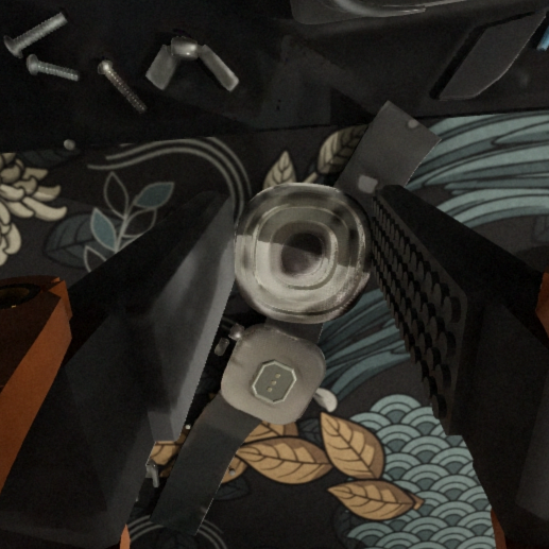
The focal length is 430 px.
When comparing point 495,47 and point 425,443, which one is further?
point 425,443

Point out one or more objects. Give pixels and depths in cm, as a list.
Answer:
- small grey hardware [179, 51]: 12.4 cm
- grey watch [274, 376]: 14.3 cm
- silver screw [103, 68]: 12.8 cm

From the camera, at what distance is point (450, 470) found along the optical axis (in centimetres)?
16.3

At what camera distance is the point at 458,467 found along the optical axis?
0.163m

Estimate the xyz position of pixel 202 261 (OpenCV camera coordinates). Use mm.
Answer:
(-12, -2, 73)

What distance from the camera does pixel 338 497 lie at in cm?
16.6

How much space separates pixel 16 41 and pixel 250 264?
9.4 cm

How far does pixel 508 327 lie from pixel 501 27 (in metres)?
0.124

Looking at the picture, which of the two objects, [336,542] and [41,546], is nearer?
[41,546]

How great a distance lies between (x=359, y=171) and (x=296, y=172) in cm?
2.0

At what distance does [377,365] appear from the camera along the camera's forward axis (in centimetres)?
15.3

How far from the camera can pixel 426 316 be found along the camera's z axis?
58 millimetres

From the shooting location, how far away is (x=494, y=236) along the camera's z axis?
14.1cm

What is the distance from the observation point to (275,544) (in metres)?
0.171

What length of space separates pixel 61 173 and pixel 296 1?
0.282 ft

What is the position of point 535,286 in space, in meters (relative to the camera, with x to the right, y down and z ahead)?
(0.029, 0.001, 0.045)

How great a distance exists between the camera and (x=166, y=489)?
16.1cm
